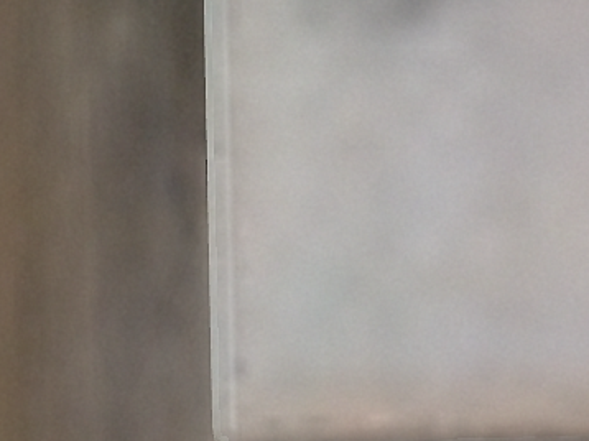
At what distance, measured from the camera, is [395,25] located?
1.328ft

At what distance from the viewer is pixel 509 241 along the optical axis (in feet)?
1.311

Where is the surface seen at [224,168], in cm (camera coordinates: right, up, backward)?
(-0.8, 0.6, -40.2)

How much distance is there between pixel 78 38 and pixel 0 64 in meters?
0.011

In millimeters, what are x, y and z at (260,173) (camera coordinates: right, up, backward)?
(-4, 6, -401)

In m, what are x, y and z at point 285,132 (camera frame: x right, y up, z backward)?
(-0.001, 0.010, -0.402)

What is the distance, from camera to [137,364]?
1.463 feet

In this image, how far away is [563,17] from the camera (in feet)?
1.328

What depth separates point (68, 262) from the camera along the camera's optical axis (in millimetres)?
449

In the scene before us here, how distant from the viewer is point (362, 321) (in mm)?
398

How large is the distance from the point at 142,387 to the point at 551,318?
70 mm

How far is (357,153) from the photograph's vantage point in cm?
40.2

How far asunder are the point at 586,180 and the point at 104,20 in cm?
8.4

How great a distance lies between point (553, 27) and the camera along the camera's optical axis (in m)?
0.404

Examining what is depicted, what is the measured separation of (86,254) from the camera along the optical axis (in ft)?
1.473
